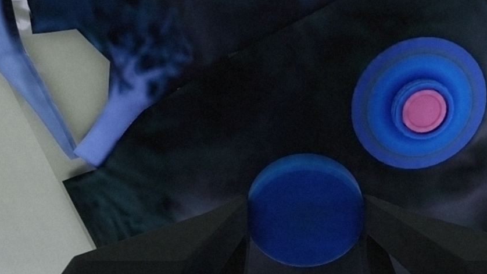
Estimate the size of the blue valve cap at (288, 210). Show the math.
Actual size ≈ 3.5 cm
Edge pixels: (247, 210), (363, 210)
Size in pixels = 363 - 247 = 116 px
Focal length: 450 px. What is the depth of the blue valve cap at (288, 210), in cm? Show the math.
Depth = focal length × actual size / size in pixels = 450 × 3.5 / 116 = 13.6 cm
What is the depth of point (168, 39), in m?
0.163
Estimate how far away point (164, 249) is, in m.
0.073
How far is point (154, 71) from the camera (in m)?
0.168
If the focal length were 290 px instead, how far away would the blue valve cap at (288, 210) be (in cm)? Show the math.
Depth = focal length × actual size / size in pixels = 290 × 3.5 / 116 = 8.8 cm
